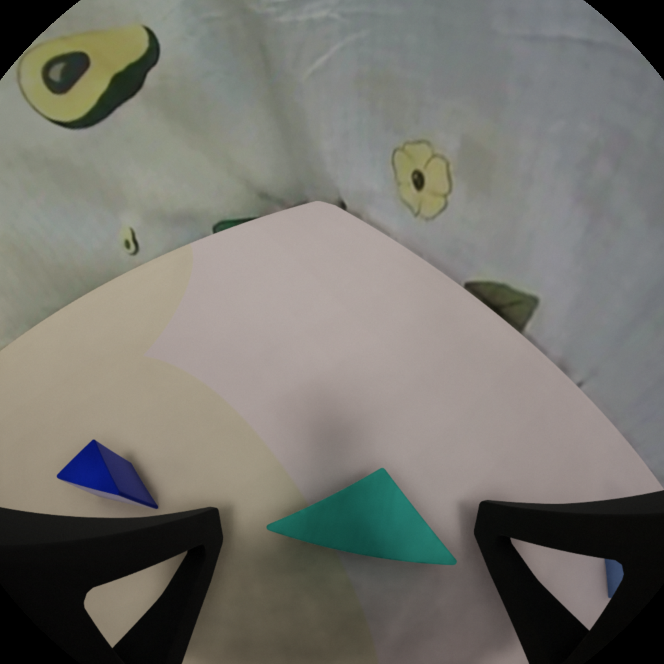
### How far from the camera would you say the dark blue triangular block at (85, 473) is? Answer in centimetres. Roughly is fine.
7cm

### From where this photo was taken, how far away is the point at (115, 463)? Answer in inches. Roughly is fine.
3in

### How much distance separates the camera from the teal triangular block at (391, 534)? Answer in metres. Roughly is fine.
0.06m

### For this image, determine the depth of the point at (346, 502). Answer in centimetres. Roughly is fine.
7cm

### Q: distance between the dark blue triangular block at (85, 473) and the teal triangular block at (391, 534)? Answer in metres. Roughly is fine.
0.11m

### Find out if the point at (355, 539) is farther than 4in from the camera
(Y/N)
N

